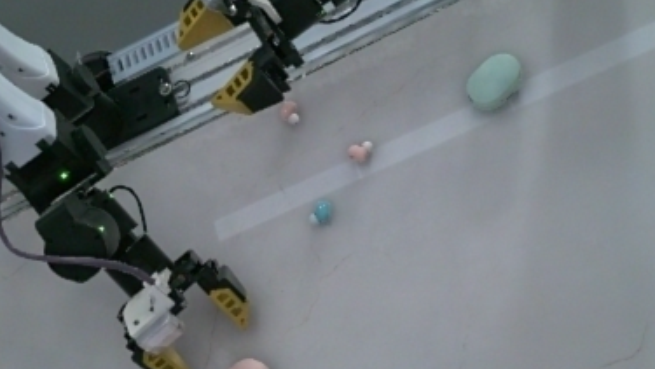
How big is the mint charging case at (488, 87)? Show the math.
True size ~ 6.1 cm
Edge pixels: (473, 103), (516, 59)
Size in pixels = sqrt((516 - 473)**2 + (103 - 59)**2) = 62 px
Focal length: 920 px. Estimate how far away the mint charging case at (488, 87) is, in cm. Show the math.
Depth = focal length * true size / size in pixels = 920 * 6.1 / 62 = 90.5 cm
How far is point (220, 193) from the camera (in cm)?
104.1
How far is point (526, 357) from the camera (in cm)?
86.7
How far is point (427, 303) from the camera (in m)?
0.917
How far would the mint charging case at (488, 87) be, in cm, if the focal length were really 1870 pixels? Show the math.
Depth = focal length * true size / size in pixels = 1870 * 6.1 / 62 = 184.0 cm
